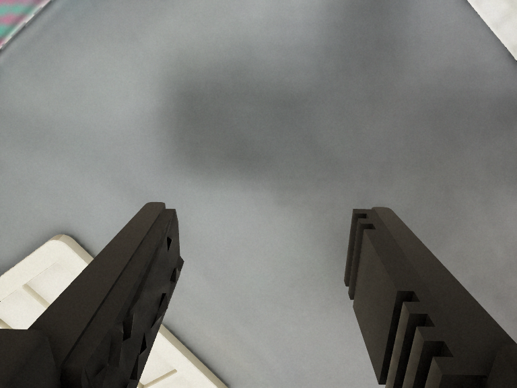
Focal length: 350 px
Query: Sideways, where's point <508, 97> compared to the fingertips in m?
Result: right: 0.096 m
Query: If the gripper moves 0.037 m in the direction it points, is it still short of point <406, 5>, or not?
Result: yep
Query: Could you tell me the side and height adjustment to line the gripper up with point <406, 5> in m?
Result: right: 0.051 m / up: 0.050 m
Query: Point <330, 157>: left or right of the hand?
Result: right
Query: Point <330, 157>: still ahead of the fingertips after they advance 0.13 m in the direction they face?
Result: nope
Query: what depth is point <508, 97> at
Report lengths in m.
Result: 0.140 m
